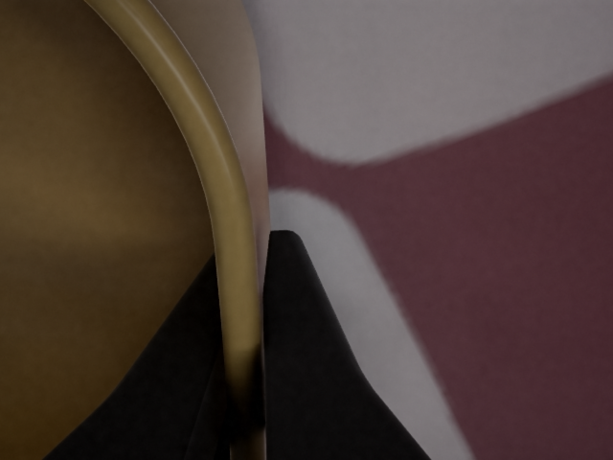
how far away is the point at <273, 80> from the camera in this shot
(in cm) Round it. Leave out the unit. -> 12
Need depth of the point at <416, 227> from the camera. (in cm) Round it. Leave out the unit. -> 13
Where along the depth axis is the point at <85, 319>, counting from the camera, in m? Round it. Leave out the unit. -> 0.12
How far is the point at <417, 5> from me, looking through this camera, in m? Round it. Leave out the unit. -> 0.11
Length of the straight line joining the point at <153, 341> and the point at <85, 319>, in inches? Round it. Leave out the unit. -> 2
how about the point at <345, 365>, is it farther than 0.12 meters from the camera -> No.
